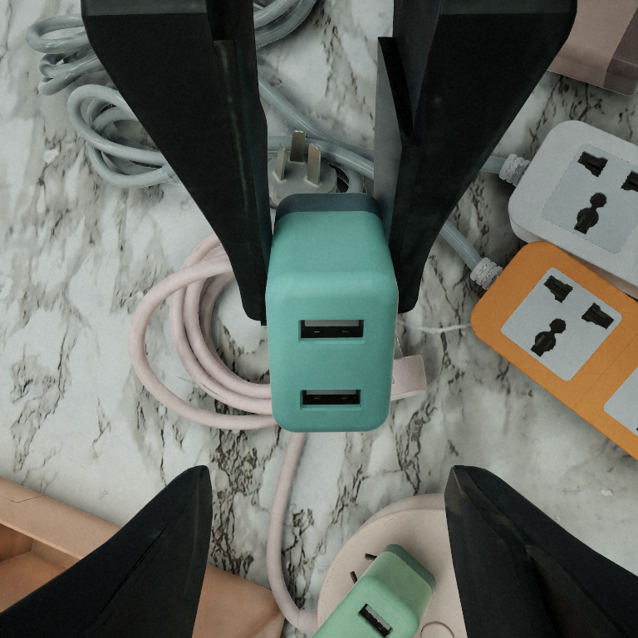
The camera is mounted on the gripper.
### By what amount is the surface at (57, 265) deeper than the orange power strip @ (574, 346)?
~12.8cm

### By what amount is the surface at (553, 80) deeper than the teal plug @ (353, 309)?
~16.8cm

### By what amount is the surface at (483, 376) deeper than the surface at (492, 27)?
~19.1cm

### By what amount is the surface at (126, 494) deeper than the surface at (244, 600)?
~5.0cm

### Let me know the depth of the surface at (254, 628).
~28.5cm

